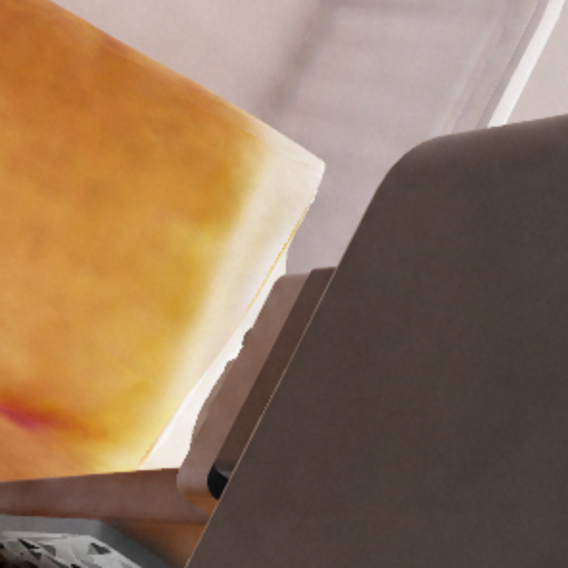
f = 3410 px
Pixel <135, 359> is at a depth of 40.3 centimeters.
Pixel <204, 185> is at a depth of 40.4 centimeters.
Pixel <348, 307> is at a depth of 32.4 centimeters.
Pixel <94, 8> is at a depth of 46.9 centimeters.
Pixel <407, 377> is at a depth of 30.8 centimeters.
